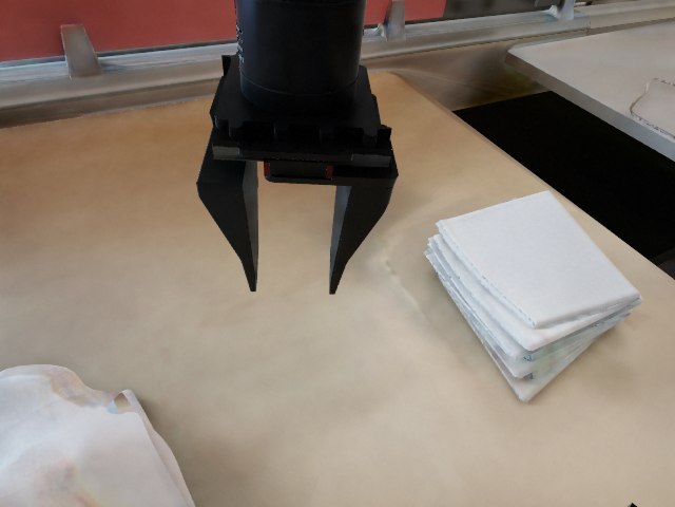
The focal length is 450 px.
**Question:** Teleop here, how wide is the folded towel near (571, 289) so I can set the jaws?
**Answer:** approx. 0.158 meters

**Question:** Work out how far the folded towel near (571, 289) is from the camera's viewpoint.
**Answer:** approx. 0.435 meters

